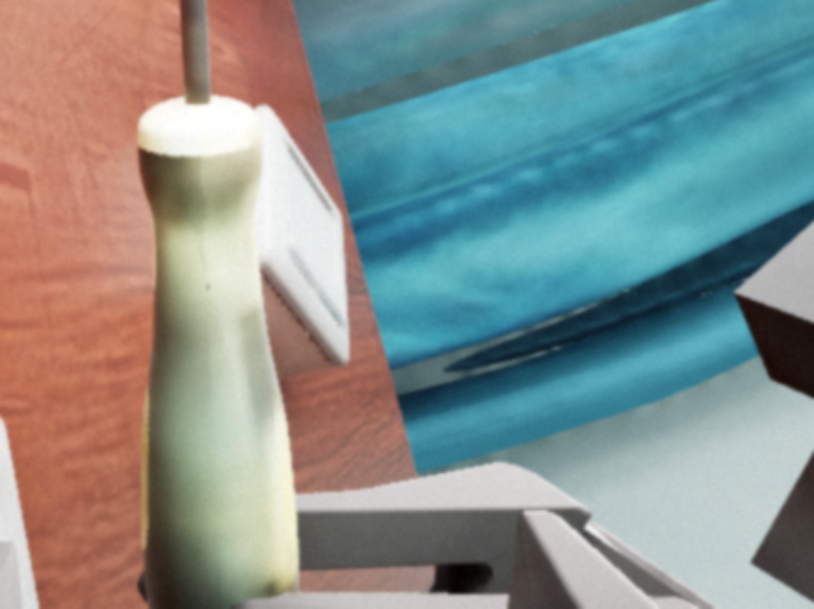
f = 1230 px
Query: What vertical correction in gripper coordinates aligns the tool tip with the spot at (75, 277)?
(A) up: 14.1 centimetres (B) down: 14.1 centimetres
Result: B
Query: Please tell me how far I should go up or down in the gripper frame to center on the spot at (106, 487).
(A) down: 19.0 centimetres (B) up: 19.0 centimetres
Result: A
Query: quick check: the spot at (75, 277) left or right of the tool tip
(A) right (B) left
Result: B
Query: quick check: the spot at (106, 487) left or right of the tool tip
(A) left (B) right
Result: A
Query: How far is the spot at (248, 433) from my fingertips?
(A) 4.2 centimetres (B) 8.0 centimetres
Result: A
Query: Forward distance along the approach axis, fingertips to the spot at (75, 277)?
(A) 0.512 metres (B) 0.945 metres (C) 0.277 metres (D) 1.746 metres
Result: C
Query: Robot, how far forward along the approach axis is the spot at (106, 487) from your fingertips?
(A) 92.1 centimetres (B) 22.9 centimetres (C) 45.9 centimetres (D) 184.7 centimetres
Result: B
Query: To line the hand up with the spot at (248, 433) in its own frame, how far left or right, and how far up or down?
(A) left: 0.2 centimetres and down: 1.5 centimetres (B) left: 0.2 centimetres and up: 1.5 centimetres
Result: A
